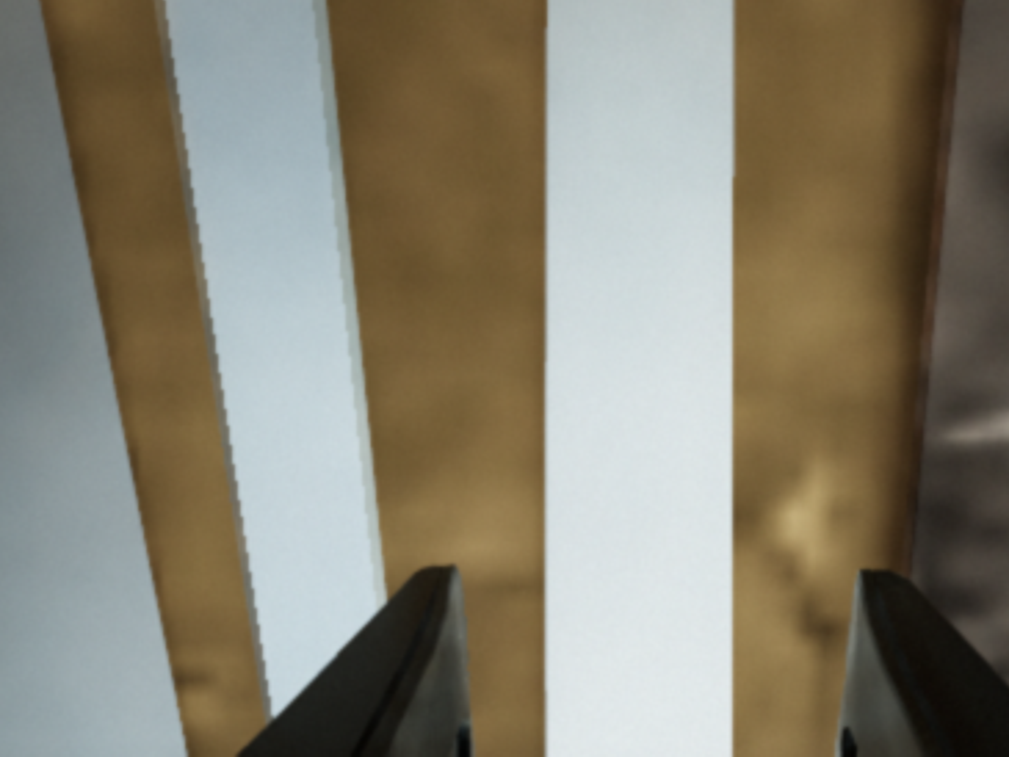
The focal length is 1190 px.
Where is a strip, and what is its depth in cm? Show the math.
Position in the image: (291, 250)
Edge pixels: (199, 294), (353, 272)
Size in pixels = √((353 - 199)² + (294 - 272)²) = 156 px
Physical size ≈ 1.7 cm
Distance from the camera = focal length × physical size / size in pixels = 1190 × 1.7 / 156 = 13.0 cm
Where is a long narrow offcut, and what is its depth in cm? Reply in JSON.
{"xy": [42, 645], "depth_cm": 14.6}
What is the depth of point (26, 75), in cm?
12.0
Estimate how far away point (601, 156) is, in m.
0.128
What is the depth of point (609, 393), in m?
0.139
